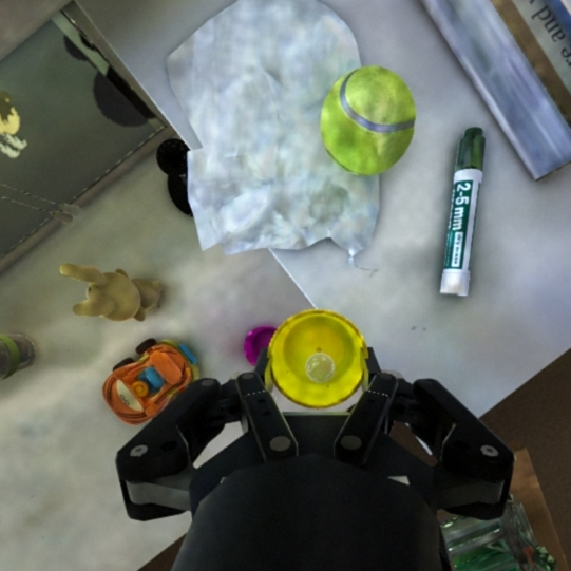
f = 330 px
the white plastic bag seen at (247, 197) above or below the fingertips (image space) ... above
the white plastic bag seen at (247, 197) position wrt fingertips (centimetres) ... left 5, up 10, forward 7
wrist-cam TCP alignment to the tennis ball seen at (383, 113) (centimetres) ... right 4, up 15
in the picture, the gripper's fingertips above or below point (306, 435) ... above
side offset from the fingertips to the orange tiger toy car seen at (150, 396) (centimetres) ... left 23
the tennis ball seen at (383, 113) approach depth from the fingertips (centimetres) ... 3
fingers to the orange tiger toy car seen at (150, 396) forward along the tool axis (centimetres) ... 19
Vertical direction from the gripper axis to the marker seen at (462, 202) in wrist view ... up
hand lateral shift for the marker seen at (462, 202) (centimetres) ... right 11
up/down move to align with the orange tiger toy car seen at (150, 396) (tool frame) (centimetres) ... down 15
